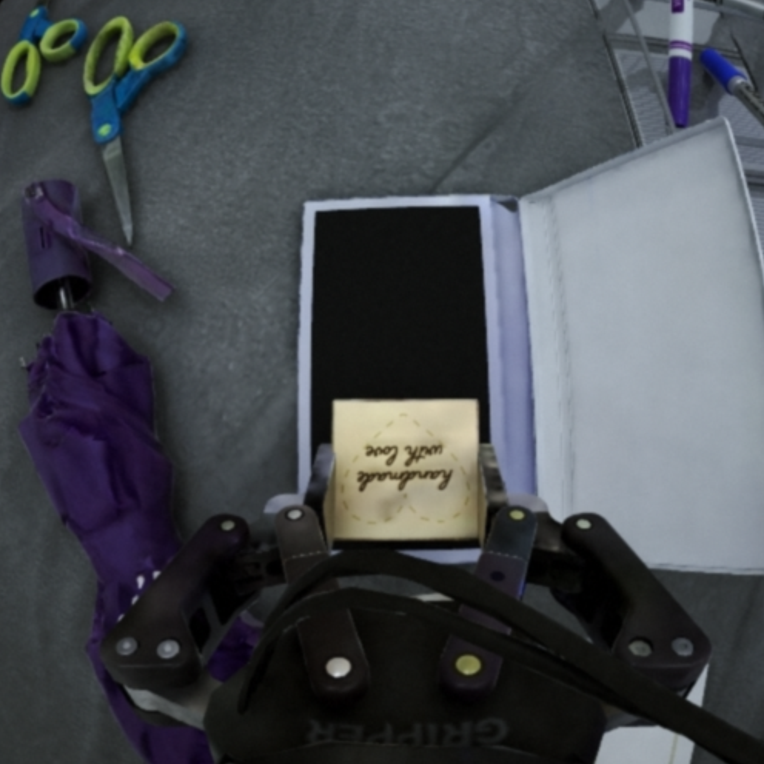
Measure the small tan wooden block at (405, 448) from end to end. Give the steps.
Physical span: about 4.8 cm
Edge pixels: (405, 398), (405, 540)
Span in pixels = 540 - 398 = 142 px
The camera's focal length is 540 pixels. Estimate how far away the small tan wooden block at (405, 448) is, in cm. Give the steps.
Distance = focal length * physical span / span in pixels = 540 * 4.8 / 142 = 18.3 cm
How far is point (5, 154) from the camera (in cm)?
30.3
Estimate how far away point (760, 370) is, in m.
0.183
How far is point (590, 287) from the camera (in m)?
0.252
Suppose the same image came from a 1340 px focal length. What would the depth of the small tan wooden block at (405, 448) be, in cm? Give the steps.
Distance = focal length * physical span / span in pixels = 1340 * 4.8 / 142 = 45.3 cm
